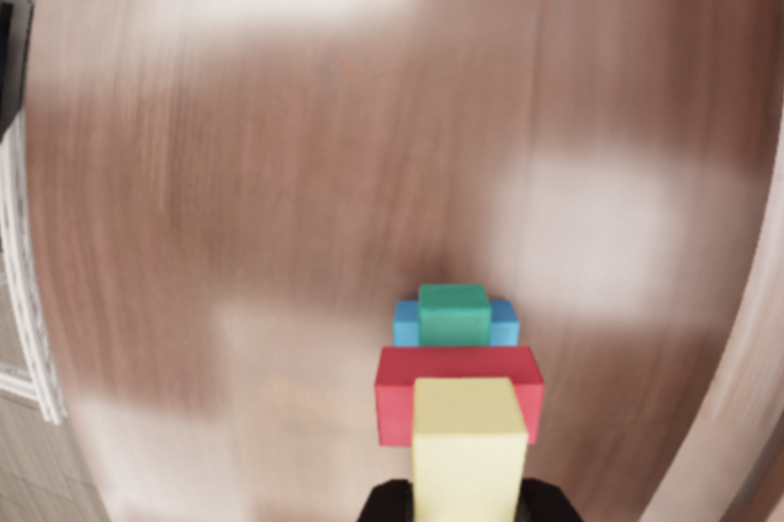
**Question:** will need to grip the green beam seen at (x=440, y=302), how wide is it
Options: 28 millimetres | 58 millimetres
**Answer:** 28 millimetres

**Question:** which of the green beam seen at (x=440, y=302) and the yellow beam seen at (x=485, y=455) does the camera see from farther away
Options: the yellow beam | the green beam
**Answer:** the green beam

